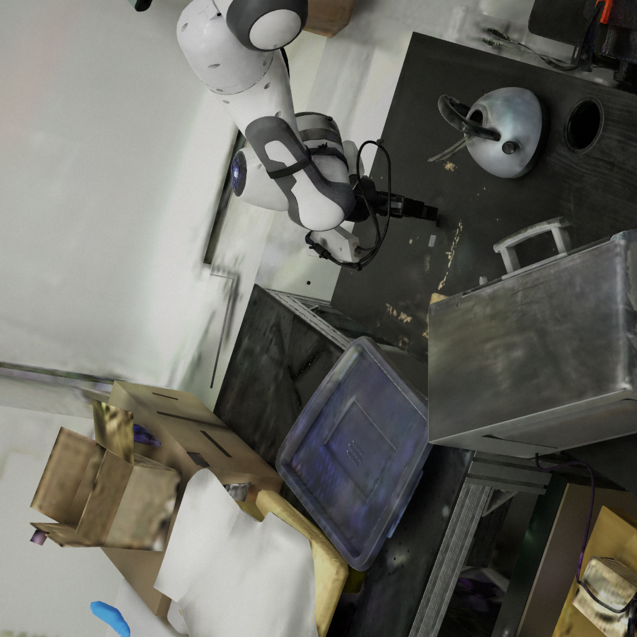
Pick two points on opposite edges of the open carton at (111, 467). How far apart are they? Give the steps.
Physical size ≈ 23.4 cm
Edge pixels: (92, 547), (125, 410)
Size in pixels = √((125 - 92)² + (547 - 410)²) = 141 px
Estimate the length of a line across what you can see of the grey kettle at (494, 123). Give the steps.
Physical size ≈ 12.9 cm
Edge pixels: (491, 91), (501, 177)
Size in pixels = √((501 - 491)² + (177 - 91)²) = 87 px
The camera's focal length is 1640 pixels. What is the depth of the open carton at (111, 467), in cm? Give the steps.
Depth = focal length · physical size / size in pixels = 1640 · 23.4 / 141 = 272.2 cm
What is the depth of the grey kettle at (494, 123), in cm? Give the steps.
Depth = focal length · physical size / size in pixels = 1640 · 12.9 / 87 = 243.2 cm
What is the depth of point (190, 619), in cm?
258.3
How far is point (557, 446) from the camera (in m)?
2.21
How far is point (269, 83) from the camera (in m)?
2.19
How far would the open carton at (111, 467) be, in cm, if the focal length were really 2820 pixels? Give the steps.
Depth = focal length · physical size / size in pixels = 2820 · 23.4 / 141 = 468.0 cm
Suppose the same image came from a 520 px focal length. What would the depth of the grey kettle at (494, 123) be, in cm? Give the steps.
Depth = focal length · physical size / size in pixels = 520 · 12.9 / 87 = 77.1 cm
